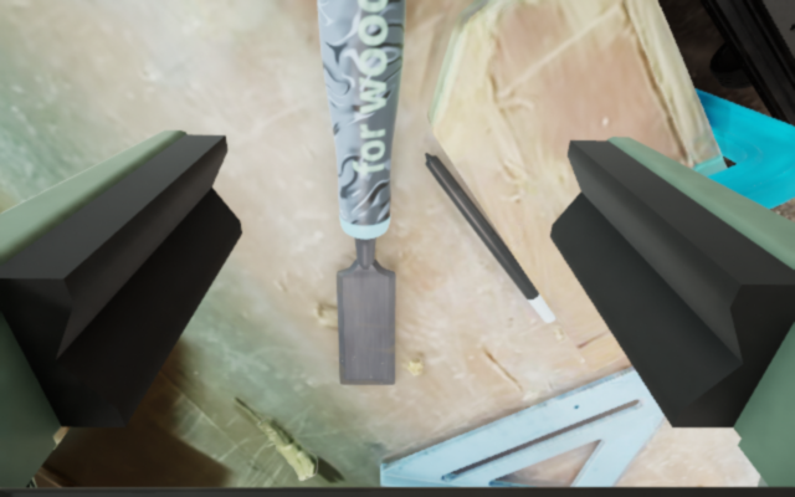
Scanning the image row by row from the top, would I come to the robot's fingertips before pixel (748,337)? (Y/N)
Y
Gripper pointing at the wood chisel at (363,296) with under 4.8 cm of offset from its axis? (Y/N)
N
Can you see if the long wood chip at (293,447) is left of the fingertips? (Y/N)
Y
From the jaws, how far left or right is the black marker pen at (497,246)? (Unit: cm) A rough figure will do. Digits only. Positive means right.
6
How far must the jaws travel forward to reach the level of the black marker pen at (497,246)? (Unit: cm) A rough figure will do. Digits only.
12
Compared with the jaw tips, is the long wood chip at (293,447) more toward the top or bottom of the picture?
bottom
